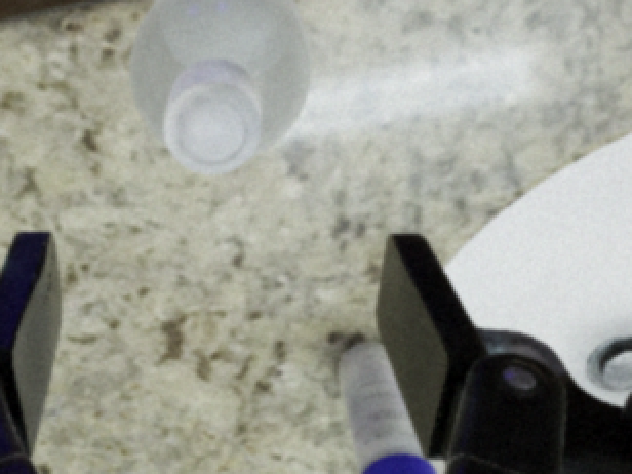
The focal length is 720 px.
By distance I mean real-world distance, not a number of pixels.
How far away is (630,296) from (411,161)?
12.96 inches

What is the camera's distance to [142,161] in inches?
14.05

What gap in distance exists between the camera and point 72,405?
1.410 feet

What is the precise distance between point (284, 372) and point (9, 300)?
0.330 m

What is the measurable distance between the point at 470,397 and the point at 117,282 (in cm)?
31.6

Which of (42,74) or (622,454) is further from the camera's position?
(42,74)

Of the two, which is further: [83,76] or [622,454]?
[83,76]

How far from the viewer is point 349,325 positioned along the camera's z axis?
42.1 centimetres

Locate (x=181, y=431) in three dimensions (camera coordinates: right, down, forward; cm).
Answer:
(-8.4, 12.0, 44.8)

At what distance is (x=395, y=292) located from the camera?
139 mm

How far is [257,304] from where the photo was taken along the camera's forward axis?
407mm

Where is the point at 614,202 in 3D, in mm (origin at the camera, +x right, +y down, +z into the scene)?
(209, -27, 565)

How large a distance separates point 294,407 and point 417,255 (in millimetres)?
328

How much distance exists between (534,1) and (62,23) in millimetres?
216

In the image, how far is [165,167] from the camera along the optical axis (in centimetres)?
36.0

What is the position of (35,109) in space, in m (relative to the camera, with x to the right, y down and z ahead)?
(-0.137, -0.062, 0.337)

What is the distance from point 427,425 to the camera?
0.401 ft

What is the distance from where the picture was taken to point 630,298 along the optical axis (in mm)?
627

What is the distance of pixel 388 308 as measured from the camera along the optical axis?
144 millimetres

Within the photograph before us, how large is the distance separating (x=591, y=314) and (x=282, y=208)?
351 millimetres
